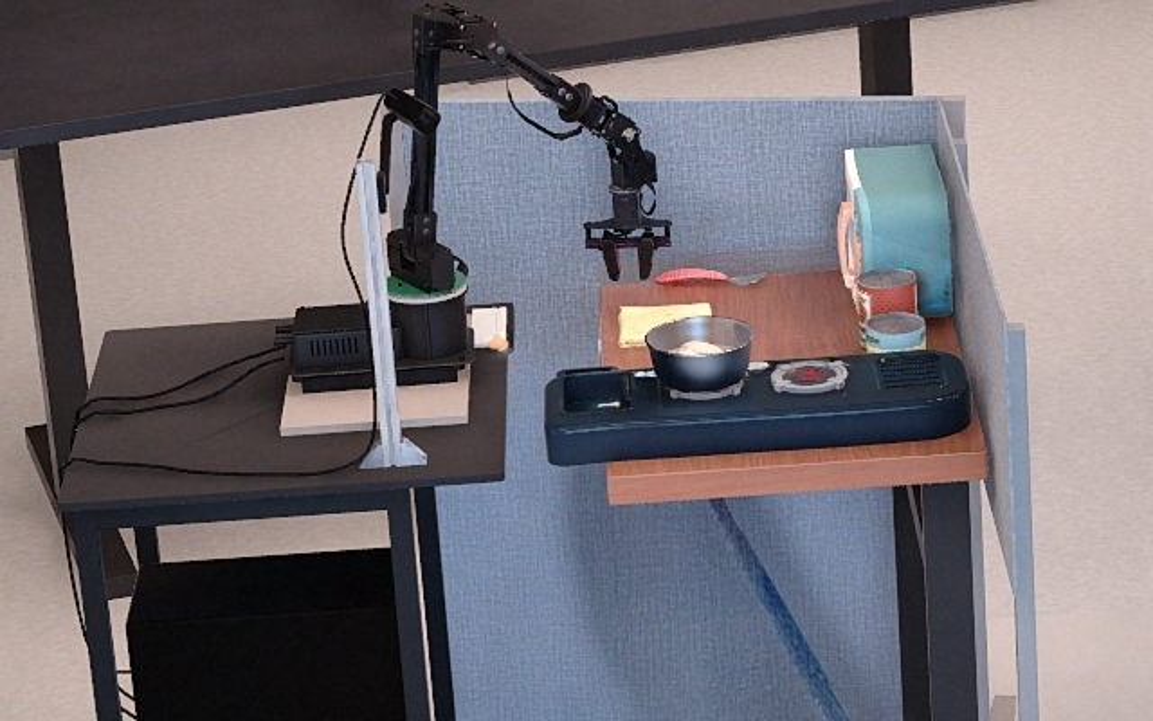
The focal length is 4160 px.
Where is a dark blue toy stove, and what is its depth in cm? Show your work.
Location: (631, 399)
Edges: (544, 419), (971, 389)
Apparent size = √((971 - 544)² + (419 - 389)²) = 428 px
Real size ≈ 45.1 cm
Depth = focal length · real size / apparent size = 4160 · 45.1 / 428 = 438.4 cm
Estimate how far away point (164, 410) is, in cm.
463.5
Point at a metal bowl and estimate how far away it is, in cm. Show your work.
Location: (672, 365)
Edges: (650, 354), (751, 354)
Apparent size = 751 - 650 = 101 px
Real size ≈ 10.7 cm
Depth = focal length · real size / apparent size = 4160 · 10.7 / 101 = 440.7 cm
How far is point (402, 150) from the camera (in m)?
4.998
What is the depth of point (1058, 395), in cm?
641.0
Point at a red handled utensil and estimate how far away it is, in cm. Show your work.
Location: (743, 280)
Edges: (659, 276), (763, 276)
Apparent size = 763 - 659 = 104 px
Real size ≈ 12.2 cm
Depth = focal length · real size / apparent size = 4160 · 12.2 / 104 = 488.0 cm
